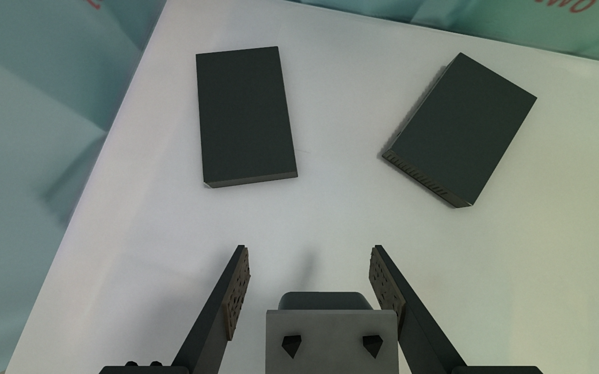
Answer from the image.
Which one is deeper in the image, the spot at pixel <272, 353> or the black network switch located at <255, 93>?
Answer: The black network switch located at <255, 93>.
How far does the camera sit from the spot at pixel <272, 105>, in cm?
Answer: Approx. 25.7 centimetres.
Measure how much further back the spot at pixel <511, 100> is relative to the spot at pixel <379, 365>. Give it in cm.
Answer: Approx. 21.4 centimetres.
